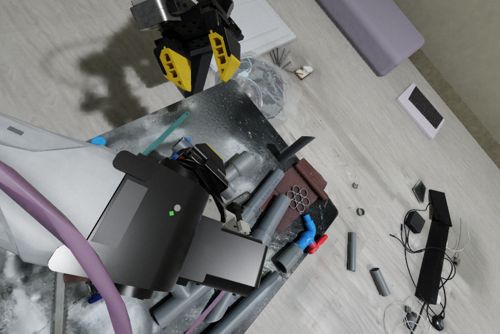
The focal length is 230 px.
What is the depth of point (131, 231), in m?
0.125
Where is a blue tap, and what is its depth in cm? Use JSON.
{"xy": [298, 248], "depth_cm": 49.5}
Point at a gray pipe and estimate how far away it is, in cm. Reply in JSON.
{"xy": [237, 312], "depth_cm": 41.2}
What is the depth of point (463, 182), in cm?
143.7
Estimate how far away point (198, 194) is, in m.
0.159
